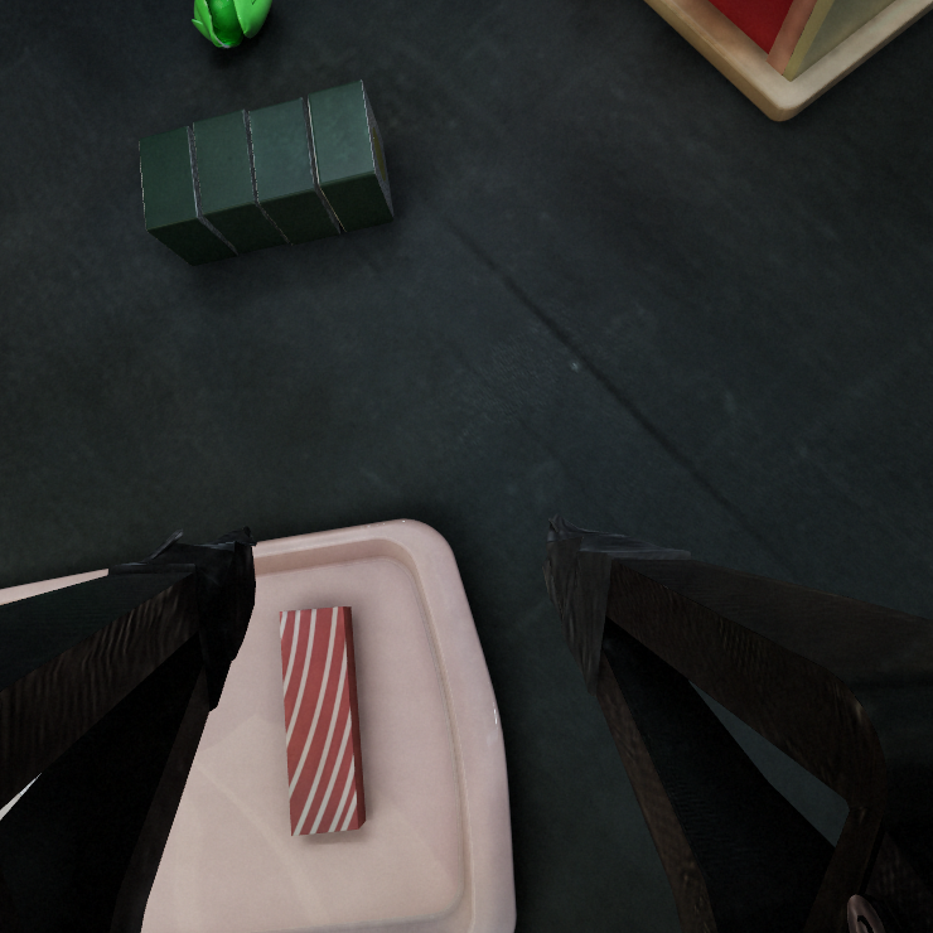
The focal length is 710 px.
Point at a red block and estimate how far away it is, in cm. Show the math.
Location: (320, 752)
Opposite edges: (313, 609), (329, 831)
Apparent span = √((329 - 313)² + (831 - 609)²) = 223 px
Physical span ≈ 7.5 cm
Depth = focal length · physical span / apparent span = 710 · 7.5 / 223 = 23.9 cm
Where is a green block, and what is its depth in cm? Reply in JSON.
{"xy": [173, 214], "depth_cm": 26.4}
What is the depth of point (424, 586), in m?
0.251
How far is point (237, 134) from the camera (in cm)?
26.4
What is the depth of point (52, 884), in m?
0.082
